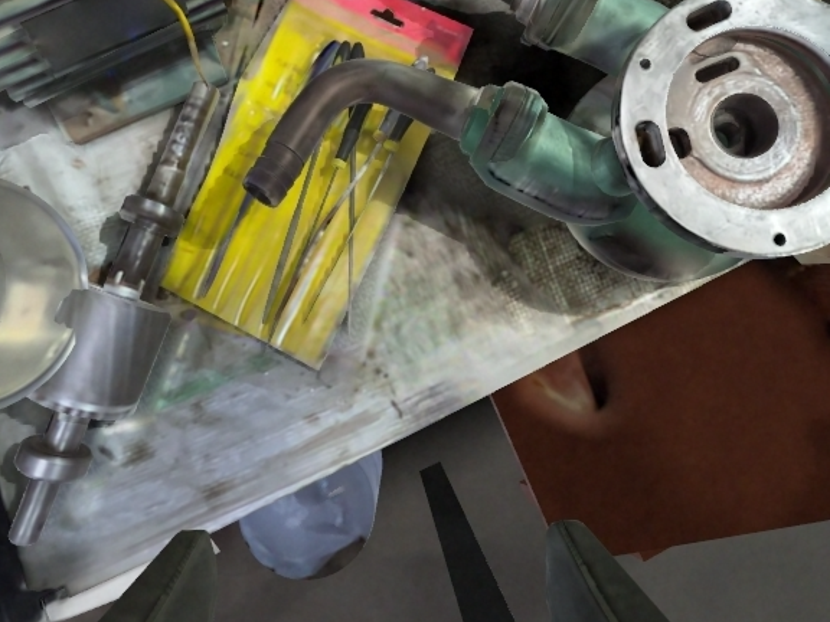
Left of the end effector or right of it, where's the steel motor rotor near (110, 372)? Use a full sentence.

The steel motor rotor near (110, 372) is positioned to the gripper's left.

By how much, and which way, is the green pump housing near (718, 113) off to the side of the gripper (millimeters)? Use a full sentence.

Relative to the jaws, the side-to-side position of the green pump housing near (718, 113) is 158mm right.

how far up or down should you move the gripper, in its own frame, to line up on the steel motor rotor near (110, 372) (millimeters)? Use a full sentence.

For the arm to point straight at the steel motor rotor near (110, 372), its up/down shift in the tool frame is 82mm down.

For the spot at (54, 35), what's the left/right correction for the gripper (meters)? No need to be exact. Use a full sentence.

Measured sideways from the fingers, the position of the spot at (54, 35) is 0.14m left.

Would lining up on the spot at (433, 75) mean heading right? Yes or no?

yes

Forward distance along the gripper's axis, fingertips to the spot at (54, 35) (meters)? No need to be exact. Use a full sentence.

The forward offset of the spot at (54, 35) from the gripper's fingertips along the tool axis is 0.20m.

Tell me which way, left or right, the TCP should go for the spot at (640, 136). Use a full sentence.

Horizontally, the spot at (640, 136) is offset from the gripper to the right.

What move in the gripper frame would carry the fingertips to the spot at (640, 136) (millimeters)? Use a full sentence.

Using the gripper's own axes, the move from the fingertips to the spot at (640, 136) is 115mm right, 26mm up and 180mm forward.

